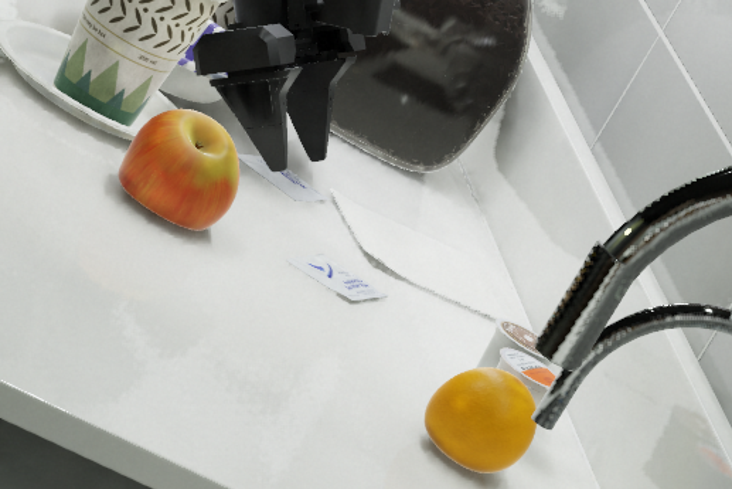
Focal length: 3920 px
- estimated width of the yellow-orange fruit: 0.07 m
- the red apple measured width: 0.07 m
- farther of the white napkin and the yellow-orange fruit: the white napkin
